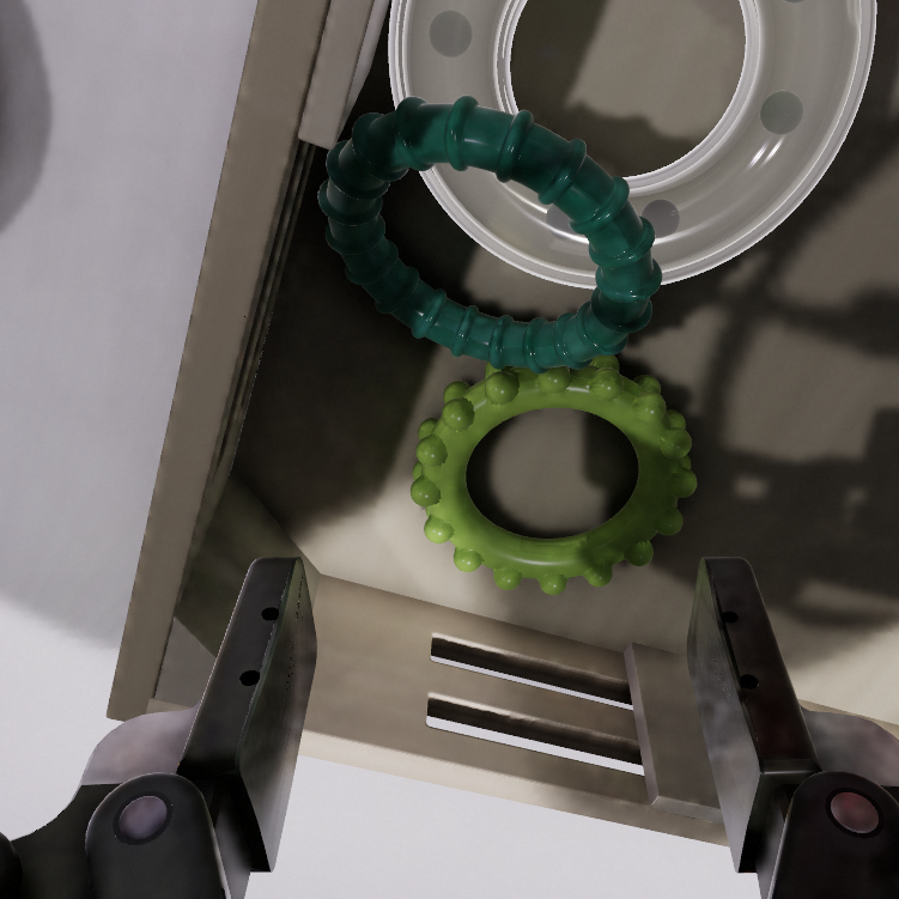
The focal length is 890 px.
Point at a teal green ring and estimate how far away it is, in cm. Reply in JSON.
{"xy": [439, 141], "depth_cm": 14.2}
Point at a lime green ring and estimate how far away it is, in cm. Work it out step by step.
Position in the image: (510, 558)
Opposite edges: (412, 484), (690, 469)
Size in the image = √((690 - 412)² + (484 - 469)²) = 278 px
True size ≈ 6.5 cm
Depth = focal length · true size / size in the image = 890 · 6.5 / 278 = 20.8 cm
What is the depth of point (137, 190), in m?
0.184
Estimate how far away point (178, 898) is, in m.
0.084
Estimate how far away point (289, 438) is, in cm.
21.5
